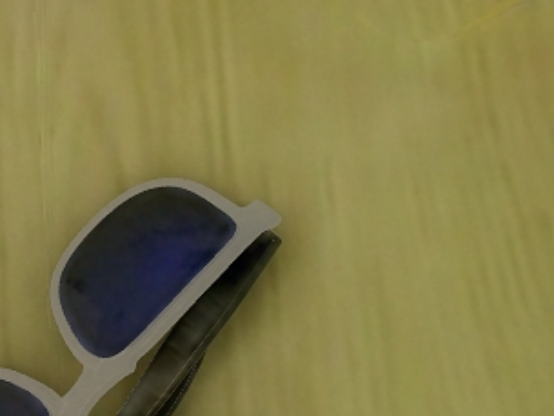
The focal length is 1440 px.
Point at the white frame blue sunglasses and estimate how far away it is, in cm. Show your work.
Pixel: (109, 267)
Edge pixels: (54, 272), (192, 383)
Span in the image = sqrt((192 - 54)**2 + (383 - 272)**2) = 177 px
Real span ~ 5.1 cm
Depth = focal length * real span / span in the image = 1440 * 5.1 / 177 = 41.5 cm
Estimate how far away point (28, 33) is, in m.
0.46
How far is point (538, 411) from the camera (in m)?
0.40
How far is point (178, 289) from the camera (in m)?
0.39
